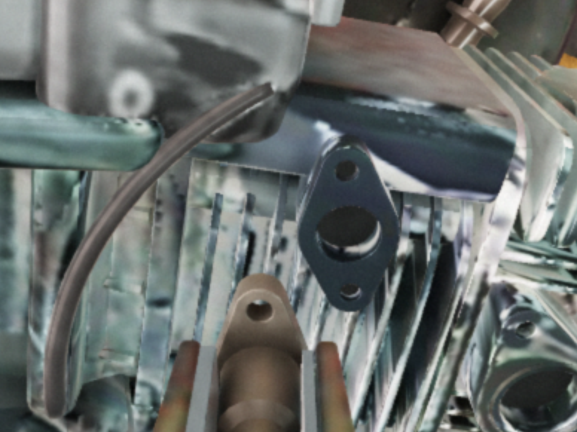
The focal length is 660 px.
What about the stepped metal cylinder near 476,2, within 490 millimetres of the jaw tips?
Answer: Yes.
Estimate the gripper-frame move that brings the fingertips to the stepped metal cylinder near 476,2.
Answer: Right: 108 millimetres, then up: 27 millimetres, then forward: 254 millimetres.
